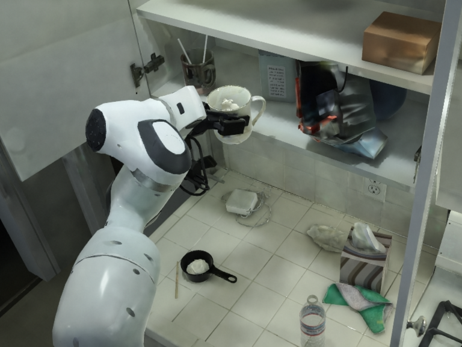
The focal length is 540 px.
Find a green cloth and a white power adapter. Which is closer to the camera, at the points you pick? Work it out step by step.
Green cloth: pixel (337, 295), depth ≈ 142.8 cm
White power adapter: pixel (244, 206), depth ≈ 167.1 cm
Compare the depths: 142.8 < 167.1
Answer: green cloth
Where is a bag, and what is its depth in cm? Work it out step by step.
Location: (323, 111)
Edge pixels: (296, 109), (373, 109)
Apparent span = 373 - 296 = 77 px
Actual span ≈ 15.4 cm
Depth = focal length × actual span / apparent span = 540 × 15.4 / 77 = 108.0 cm
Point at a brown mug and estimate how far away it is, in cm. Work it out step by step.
Location: (199, 76)
Edge pixels: (195, 48), (202, 94)
Apparent span = √((202 - 195)² + (94 - 48)²) = 47 px
Actual span ≈ 11.7 cm
Depth = focal length × actual span / apparent span = 540 × 11.7 / 47 = 134.4 cm
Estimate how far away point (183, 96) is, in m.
0.94
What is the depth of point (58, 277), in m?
2.72
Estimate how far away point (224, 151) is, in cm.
182.1
